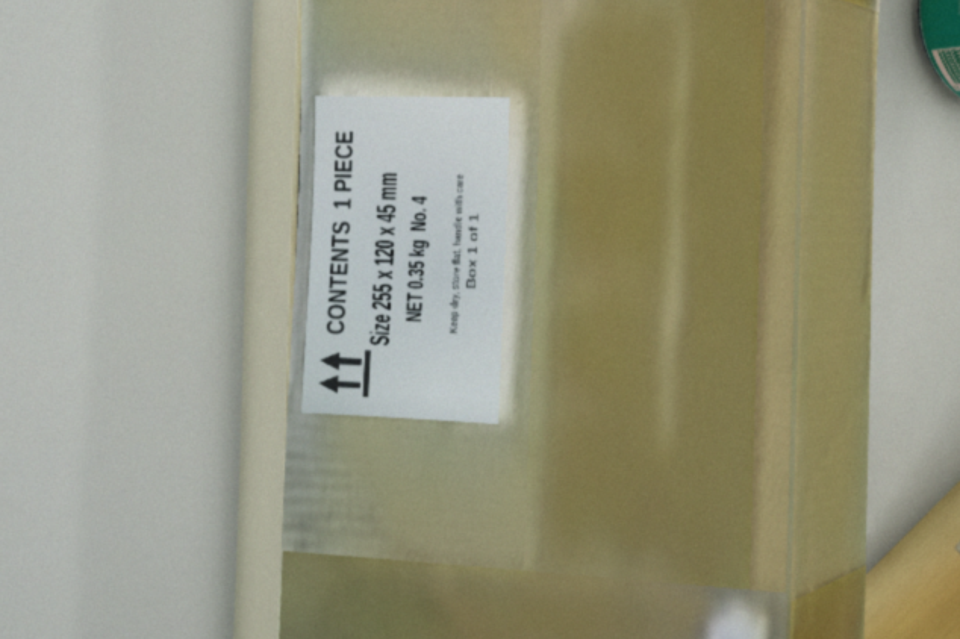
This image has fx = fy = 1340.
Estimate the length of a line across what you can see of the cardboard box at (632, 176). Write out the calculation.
Actual size ≈ 15.7 cm
Opposite edges: (248, 167), (873, 183)
Size in pixels = √((873 - 248)² + (183 - 167)²) = 625 px
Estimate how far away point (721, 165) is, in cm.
30.4
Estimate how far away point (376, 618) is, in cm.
31.5
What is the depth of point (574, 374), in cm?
30.8
